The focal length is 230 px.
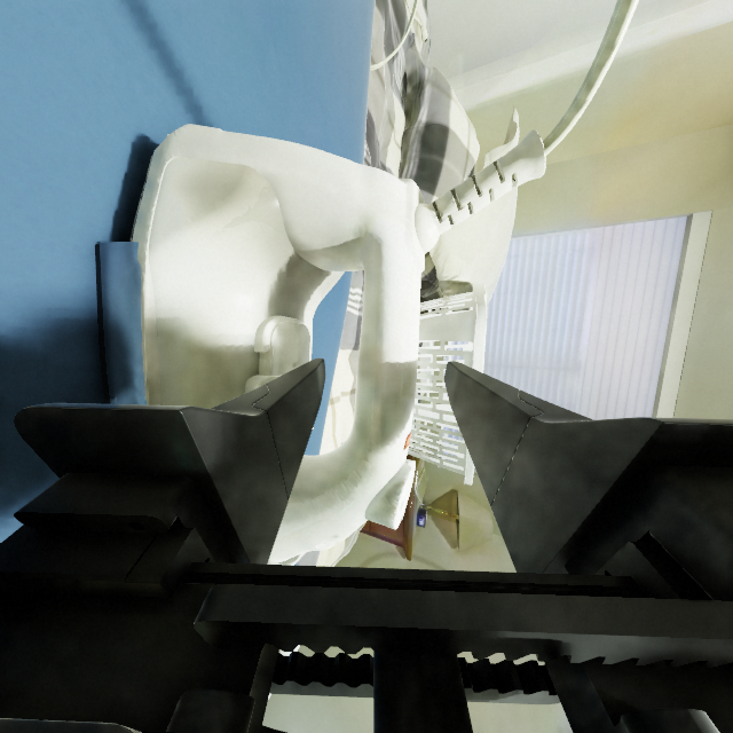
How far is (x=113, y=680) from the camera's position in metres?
0.029

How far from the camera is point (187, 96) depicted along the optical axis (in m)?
0.123

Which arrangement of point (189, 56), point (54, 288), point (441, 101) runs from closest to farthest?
1. point (54, 288)
2. point (189, 56)
3. point (441, 101)

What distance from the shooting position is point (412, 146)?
22.50 inches

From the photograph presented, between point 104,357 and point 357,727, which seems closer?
point 104,357

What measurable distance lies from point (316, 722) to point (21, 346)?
1.699m

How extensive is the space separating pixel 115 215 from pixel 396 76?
773 mm

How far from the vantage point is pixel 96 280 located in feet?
0.323

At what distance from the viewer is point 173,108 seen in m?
0.118

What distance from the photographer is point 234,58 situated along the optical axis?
0.144m

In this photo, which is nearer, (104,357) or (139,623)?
(139,623)

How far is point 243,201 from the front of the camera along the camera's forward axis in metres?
0.090

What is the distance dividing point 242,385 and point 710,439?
0.140 m

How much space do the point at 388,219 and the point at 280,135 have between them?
170 mm

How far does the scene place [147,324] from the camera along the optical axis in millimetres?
93

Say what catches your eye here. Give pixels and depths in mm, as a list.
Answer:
- iron power cord [497, 179]: 85 mm
- white laundry basket [477, 320]: 491 mm

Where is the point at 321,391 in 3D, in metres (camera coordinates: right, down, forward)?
(-0.020, 0.011, 0.102)

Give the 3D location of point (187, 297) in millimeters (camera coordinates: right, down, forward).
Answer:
(-76, -29, 99)
